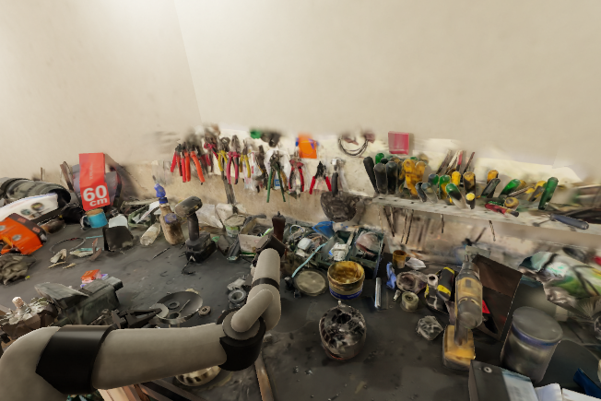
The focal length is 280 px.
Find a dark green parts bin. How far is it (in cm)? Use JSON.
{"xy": [371, 260], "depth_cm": 101.5}
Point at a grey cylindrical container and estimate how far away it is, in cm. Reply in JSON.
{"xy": [529, 355], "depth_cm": 64.4}
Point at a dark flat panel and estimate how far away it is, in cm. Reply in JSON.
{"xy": [495, 292], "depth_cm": 73.3}
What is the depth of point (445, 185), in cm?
81.7
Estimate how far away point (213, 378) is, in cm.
68.8
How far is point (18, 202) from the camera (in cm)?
124.1
